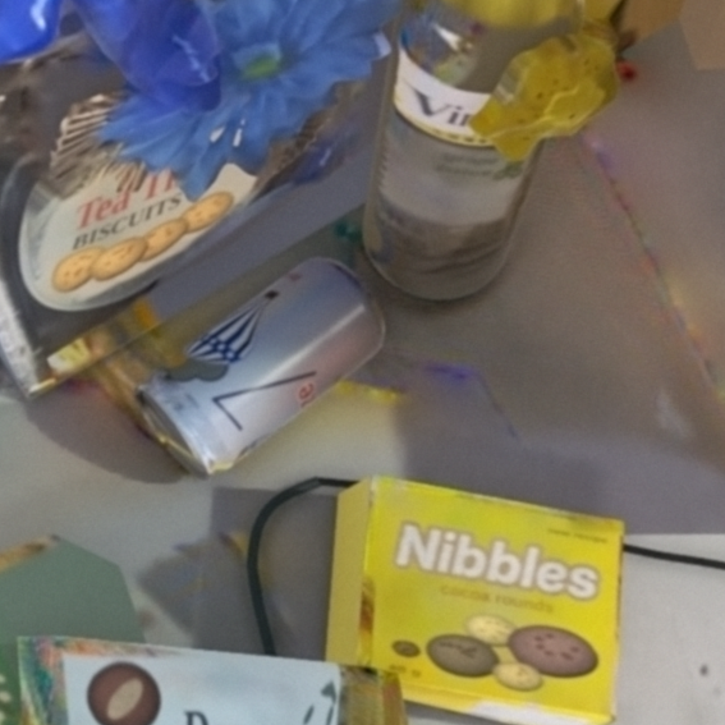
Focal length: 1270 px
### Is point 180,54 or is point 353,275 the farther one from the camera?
point 353,275

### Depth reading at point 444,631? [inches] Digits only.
21.2

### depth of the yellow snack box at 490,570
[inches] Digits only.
21.7

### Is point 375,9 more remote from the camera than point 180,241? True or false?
false

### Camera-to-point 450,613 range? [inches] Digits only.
21.3

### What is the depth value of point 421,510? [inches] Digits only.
22.1

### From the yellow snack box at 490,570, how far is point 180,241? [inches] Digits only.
8.8

